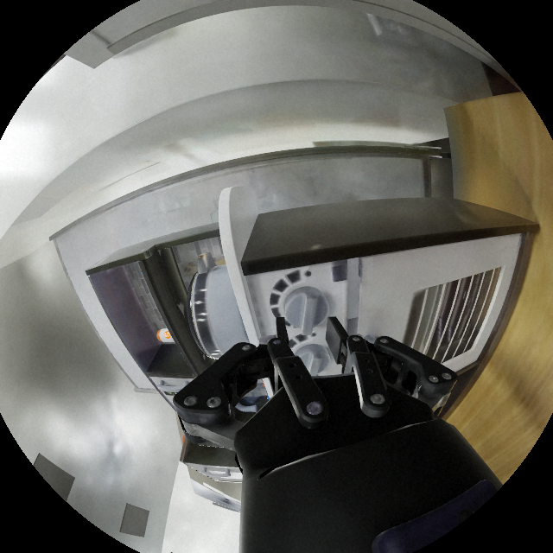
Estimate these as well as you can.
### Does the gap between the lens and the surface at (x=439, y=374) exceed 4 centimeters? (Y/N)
Y

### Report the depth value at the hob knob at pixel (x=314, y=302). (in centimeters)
approx. 17 centimeters

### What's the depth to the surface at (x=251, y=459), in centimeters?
approx. 5 centimeters

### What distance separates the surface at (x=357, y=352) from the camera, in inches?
approx. 4 inches

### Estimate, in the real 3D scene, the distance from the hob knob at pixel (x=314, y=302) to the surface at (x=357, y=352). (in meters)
approx. 0.07 meters

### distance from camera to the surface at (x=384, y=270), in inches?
approx. 7 inches

